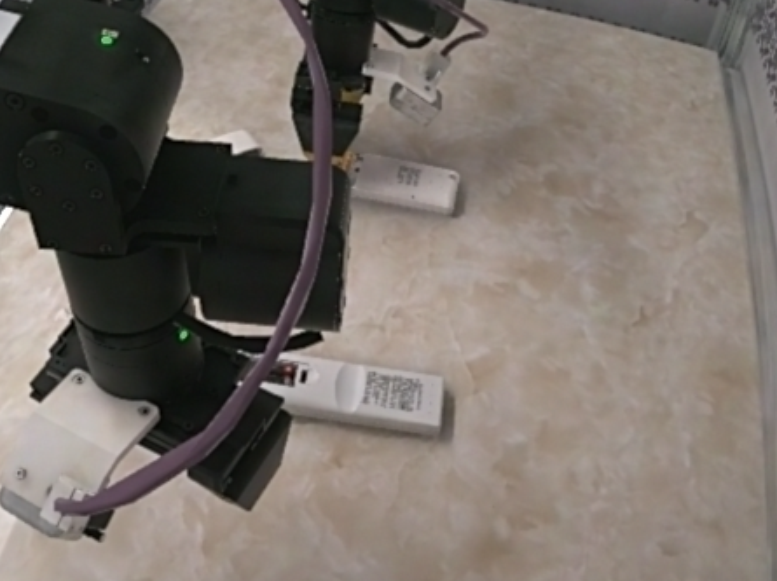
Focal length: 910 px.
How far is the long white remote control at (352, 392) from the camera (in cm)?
69.6
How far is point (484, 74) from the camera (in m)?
0.977
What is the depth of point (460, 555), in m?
0.630
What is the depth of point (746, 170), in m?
0.935
